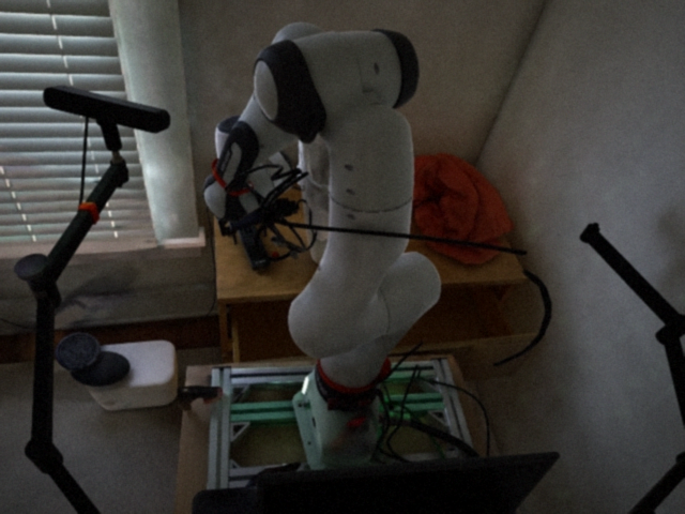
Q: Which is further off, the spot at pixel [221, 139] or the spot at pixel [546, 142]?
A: the spot at pixel [546, 142]
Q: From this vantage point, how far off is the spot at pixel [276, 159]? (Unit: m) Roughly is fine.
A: 1.0 m
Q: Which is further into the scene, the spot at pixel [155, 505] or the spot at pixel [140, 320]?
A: the spot at pixel [140, 320]
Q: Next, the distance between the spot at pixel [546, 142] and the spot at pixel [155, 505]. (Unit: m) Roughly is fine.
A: 1.5 m
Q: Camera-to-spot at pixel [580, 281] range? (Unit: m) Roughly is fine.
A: 1.2 m
